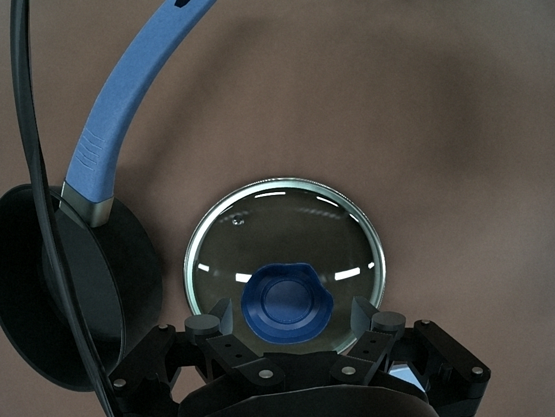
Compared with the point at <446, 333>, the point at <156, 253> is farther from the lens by 0.12 metres.
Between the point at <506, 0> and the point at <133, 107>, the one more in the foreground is the point at <133, 107>.
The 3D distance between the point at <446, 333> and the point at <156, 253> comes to 0.22 metres.
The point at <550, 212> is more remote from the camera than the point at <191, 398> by 0.16 metres.
